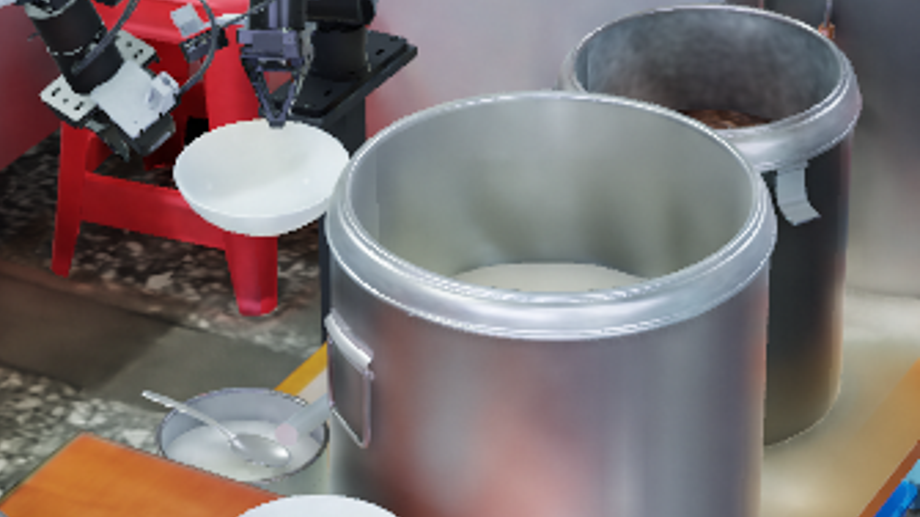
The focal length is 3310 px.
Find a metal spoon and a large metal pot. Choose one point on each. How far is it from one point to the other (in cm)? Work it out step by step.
Metal spoon: pixel (248, 449), depth ≈ 310.5 cm
Large metal pot: pixel (514, 314), depth ≈ 272.4 cm
Gap in the image plane ≈ 25.9 cm
Depth gap = 310.5 − 272.4 = 38.1 cm
Total distance = √(gap in the image plane² + depth gap²) = √(25.9² + 38.1²) = 46.1 cm
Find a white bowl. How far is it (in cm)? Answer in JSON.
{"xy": [295, 171], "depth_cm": 331.4}
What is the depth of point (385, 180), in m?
2.997
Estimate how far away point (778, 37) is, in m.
3.238
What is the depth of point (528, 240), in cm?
310.5
